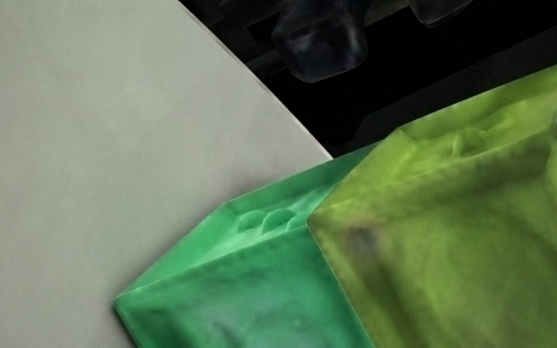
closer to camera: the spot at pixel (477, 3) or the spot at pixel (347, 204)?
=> The spot at pixel (347, 204).
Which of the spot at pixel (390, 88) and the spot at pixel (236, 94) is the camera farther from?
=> The spot at pixel (390, 88).
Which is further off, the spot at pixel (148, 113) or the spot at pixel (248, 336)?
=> The spot at pixel (148, 113).
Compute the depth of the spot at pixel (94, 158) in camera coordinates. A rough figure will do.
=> 29 centimetres.
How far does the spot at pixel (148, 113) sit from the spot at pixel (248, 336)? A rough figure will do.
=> 7 centimetres.
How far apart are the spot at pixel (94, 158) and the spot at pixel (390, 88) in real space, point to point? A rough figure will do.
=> 51 centimetres.
